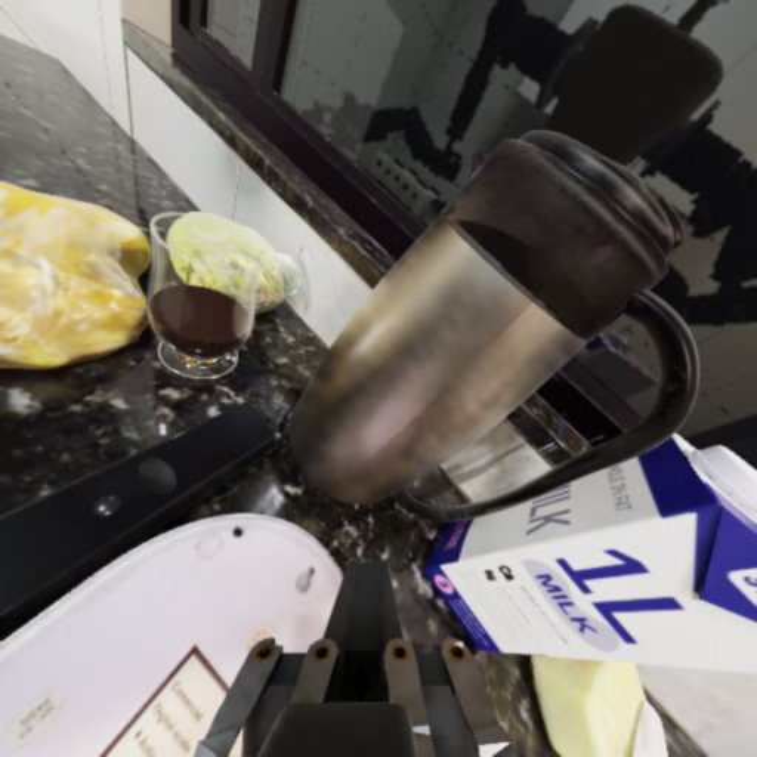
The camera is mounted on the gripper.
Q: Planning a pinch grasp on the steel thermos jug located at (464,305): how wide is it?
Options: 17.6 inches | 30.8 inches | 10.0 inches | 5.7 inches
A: 5.7 inches
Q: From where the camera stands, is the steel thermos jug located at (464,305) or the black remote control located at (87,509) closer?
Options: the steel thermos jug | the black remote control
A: the steel thermos jug
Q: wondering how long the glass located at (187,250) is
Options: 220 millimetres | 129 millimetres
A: 129 millimetres
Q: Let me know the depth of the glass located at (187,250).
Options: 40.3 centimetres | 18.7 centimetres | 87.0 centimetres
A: 18.7 centimetres
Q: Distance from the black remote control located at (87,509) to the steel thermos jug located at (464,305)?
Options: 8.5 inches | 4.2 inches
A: 8.5 inches
